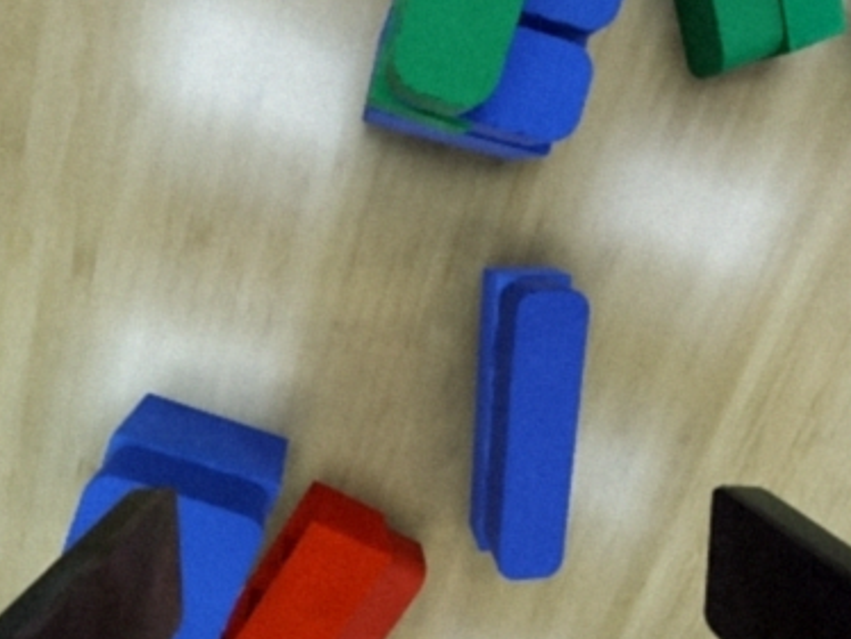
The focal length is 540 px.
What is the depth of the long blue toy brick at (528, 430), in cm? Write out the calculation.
Physical size: about 12.8 cm
Edge pixels: (520, 579), (537, 268)
Size in the image = sqrt((537 - 520)^2 + (579 - 268)^2) = 311 px
Depth = focal length * physical size / size in the image = 540 * 12.8 / 311 = 22.2 cm
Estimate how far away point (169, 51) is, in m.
0.195
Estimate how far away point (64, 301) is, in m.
0.213
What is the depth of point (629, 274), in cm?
23.7
